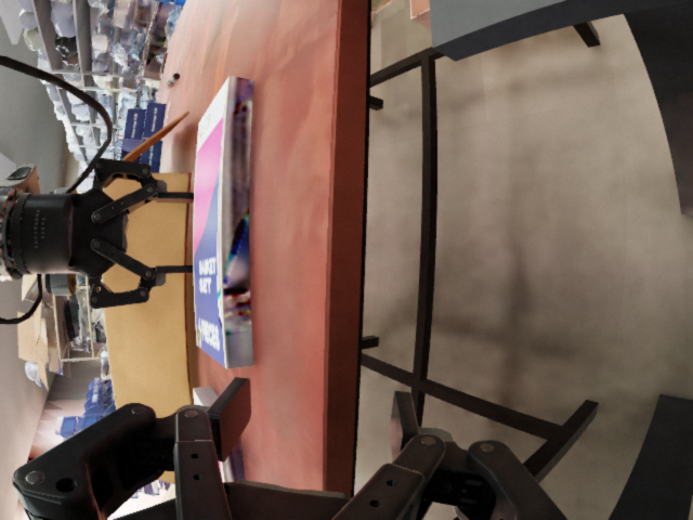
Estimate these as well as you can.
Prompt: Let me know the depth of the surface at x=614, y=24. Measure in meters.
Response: About 0.707 meters.

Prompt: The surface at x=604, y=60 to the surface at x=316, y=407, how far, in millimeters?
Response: approx 1199 millimeters

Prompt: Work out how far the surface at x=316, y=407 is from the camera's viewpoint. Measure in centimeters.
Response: 17.2 centimeters.

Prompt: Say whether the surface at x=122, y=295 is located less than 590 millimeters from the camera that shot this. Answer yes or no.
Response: yes

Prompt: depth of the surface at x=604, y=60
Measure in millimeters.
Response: Roughly 765 millimeters from the viewpoint.

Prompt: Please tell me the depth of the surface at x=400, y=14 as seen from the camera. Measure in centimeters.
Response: 145.9 centimeters.

